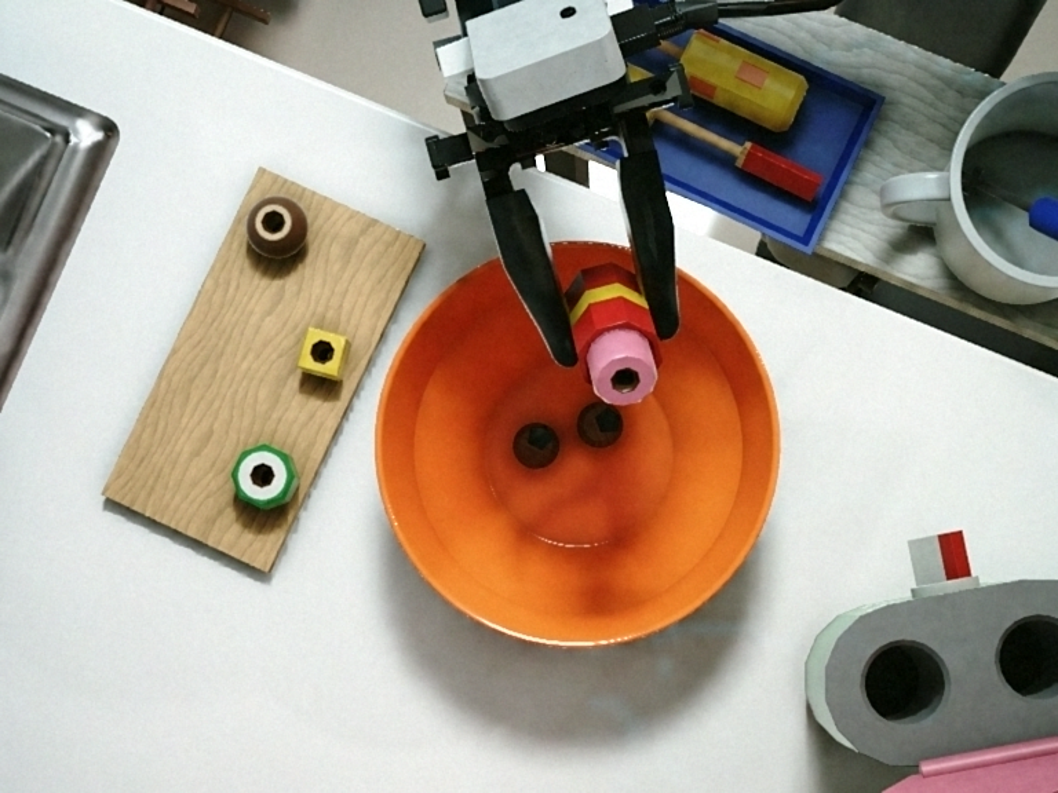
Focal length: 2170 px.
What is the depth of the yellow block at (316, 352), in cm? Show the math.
Actual size ≈ 1.9 cm
Opposite edges: (301, 348), (346, 360)
Size in pixels = √((346 − 301)² + (360 − 348)²) = 47 px
Depth = focal length × actual size / size in pixels = 2170 × 1.9 / 47 = 87.7 cm
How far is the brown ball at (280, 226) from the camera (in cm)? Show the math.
Actual size ≈ 2.5 cm
Opposite edges: (245, 226), (308, 226)
Size in pixels = 308 − 245 = 63 px
Depth = focal length × actual size / size in pixels = 2170 × 2.5 / 63 = 86.1 cm
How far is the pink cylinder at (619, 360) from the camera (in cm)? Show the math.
Actual size ≈ 2.6 cm
Opposite edges: (612, 330), (630, 403)
Size in pixels = √((630 − 612)² + (403 − 330)²) = 75 px
Depth = focal length × actual size / size in pixels = 2170 × 2.6 / 75 = 75.2 cm
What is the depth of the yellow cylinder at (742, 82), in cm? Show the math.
Actual size ≈ 5.6 cm
Opposite edges: (683, 55), (798, 108)
Size in pixels = √((798 − 683)² + (108 − 55)²) = 127 px
Depth = focal length × actual size / size in pixels = 2170 × 5.6 / 127 = 95.7 cm
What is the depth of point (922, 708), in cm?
82.7
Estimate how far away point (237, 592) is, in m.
0.889
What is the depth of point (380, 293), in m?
0.891
